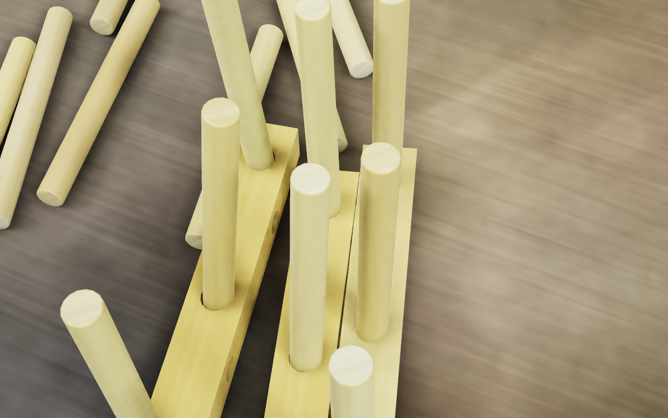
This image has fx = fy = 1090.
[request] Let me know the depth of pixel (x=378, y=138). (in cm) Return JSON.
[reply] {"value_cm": 32.4}
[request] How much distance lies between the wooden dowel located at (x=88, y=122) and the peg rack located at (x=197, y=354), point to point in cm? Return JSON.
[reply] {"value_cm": 10.2}
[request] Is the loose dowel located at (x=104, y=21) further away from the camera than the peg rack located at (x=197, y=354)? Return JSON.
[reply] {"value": true}
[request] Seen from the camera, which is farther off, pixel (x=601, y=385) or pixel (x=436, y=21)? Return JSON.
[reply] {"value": "pixel (x=436, y=21)"}
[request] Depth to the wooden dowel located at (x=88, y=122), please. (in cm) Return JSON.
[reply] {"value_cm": 37.3}
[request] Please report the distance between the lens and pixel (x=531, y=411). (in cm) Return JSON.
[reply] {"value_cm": 32.1}
